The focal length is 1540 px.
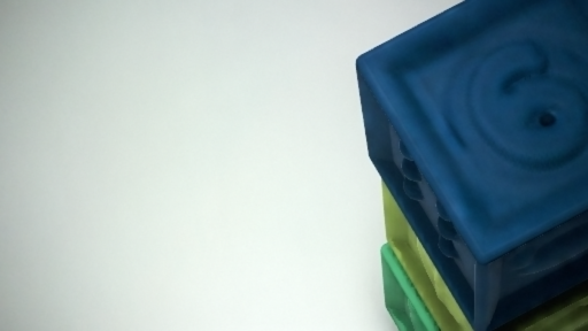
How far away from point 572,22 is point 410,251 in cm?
10.4

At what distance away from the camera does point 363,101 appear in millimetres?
344

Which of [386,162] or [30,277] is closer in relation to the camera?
[386,162]

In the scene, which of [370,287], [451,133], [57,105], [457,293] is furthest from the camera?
[57,105]

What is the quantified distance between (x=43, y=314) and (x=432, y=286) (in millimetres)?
137

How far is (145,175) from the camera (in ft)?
1.635

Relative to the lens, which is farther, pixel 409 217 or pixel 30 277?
pixel 30 277

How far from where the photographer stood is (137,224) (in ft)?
1.614

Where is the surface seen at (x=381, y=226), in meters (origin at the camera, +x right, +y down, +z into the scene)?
(0.028, 0.019, 0.484)

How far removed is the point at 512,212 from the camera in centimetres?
31.5

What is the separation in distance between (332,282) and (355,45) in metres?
0.082

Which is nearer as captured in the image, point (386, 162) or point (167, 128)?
point (386, 162)

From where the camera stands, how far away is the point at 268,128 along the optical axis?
50.1 cm

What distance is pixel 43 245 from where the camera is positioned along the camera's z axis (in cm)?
49.2

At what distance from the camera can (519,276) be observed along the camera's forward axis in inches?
13.51

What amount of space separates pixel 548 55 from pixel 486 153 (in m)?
0.027

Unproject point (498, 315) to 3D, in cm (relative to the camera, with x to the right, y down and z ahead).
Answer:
(4.7, 3.5, 35.4)

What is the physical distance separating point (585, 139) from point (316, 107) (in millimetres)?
191

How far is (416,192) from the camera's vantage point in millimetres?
354

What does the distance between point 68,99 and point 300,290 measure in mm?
103

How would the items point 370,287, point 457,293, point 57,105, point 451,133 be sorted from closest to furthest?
point 451,133 < point 457,293 < point 370,287 < point 57,105

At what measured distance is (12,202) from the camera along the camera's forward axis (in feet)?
1.637

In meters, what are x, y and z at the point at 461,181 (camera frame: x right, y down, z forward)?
(0.035, 0.003, 0.317)
